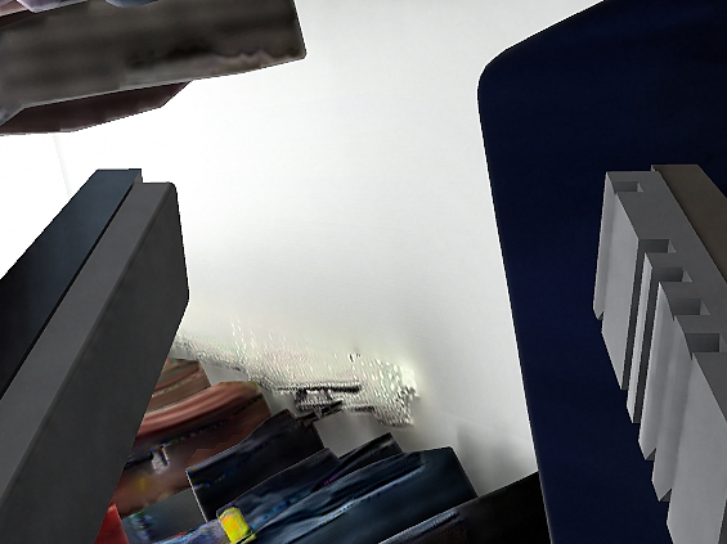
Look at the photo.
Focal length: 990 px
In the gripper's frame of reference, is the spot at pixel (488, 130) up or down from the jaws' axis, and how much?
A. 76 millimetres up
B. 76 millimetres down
B.

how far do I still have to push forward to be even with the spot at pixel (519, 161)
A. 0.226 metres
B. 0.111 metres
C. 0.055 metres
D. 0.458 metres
A.

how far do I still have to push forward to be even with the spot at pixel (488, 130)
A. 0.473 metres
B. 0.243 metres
B.

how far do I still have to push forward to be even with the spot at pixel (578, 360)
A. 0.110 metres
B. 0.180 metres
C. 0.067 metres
B.

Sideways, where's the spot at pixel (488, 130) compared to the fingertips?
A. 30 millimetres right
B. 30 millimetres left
A.

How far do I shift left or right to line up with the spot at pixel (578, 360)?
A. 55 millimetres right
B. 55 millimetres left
A.

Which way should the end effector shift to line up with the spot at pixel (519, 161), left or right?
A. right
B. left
A.

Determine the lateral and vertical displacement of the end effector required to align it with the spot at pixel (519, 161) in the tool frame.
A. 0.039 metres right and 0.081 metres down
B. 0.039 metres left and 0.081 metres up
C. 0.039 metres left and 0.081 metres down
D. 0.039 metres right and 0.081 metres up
A.

